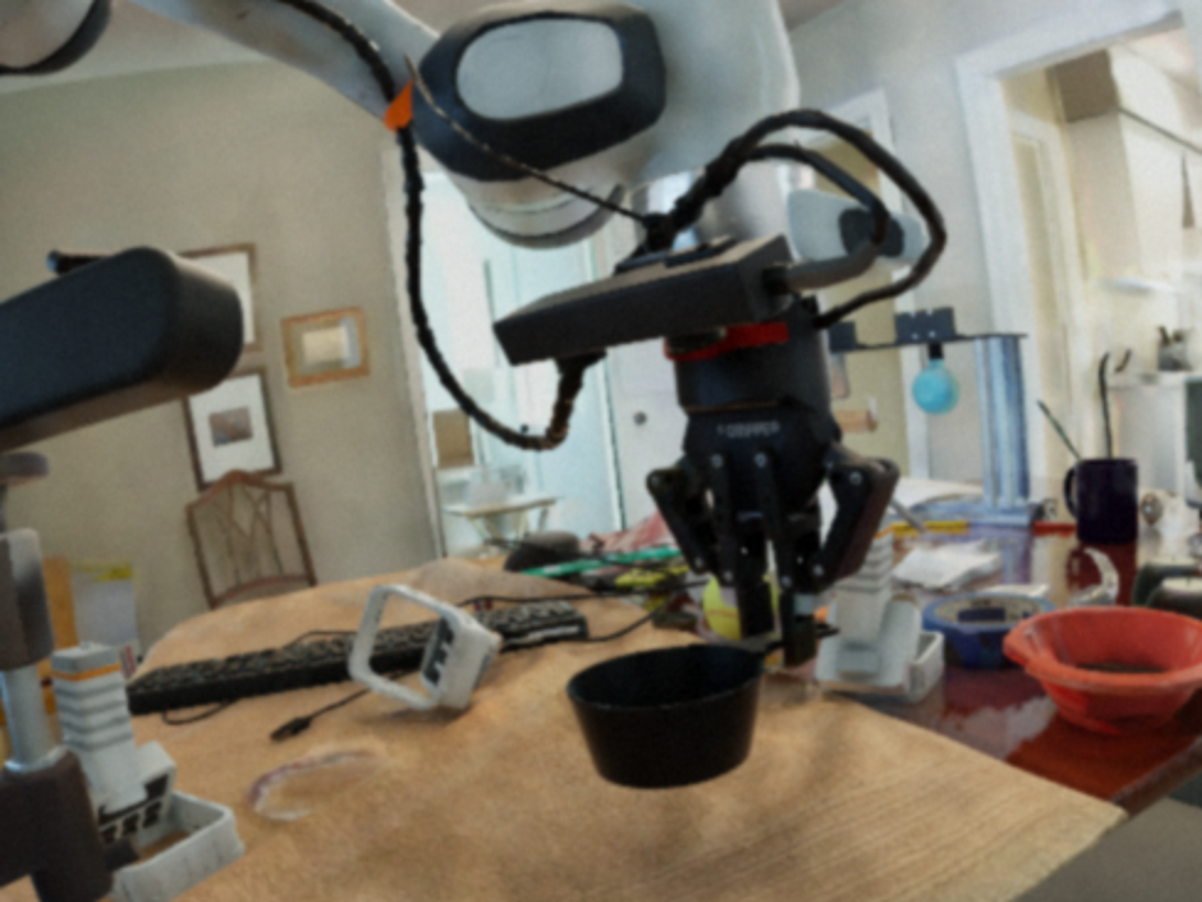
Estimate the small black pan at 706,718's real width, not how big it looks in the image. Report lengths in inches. 2.9 inches
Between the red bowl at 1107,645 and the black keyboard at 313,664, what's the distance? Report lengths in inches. 24.5 inches
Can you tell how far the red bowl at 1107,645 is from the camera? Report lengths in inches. 19.2 inches
